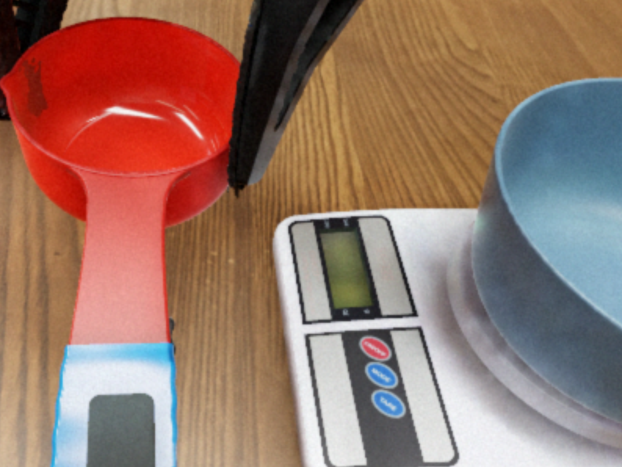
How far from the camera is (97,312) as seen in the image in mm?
112

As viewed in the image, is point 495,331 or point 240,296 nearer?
point 495,331

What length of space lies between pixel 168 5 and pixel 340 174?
0.748ft

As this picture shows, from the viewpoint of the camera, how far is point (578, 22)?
58.0 centimetres

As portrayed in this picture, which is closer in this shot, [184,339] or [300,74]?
[300,74]

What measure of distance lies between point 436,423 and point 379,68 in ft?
1.00

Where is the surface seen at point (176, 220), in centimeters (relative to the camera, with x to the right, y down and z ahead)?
(-3.6, -0.3, 15.4)

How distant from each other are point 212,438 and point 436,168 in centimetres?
24.1

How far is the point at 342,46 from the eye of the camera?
1.617 ft

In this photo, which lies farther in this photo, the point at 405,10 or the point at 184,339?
the point at 405,10

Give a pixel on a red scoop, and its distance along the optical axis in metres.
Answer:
(155,143), 0.183 metres

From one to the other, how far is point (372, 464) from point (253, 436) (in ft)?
0.18

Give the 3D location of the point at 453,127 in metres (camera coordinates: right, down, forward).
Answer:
(0.096, -0.072, 0.445)

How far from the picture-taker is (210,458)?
24.6 cm

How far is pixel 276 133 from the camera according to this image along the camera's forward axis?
15.3cm

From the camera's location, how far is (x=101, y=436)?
0.10m

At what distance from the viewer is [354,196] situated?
378mm

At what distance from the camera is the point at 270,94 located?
133 mm
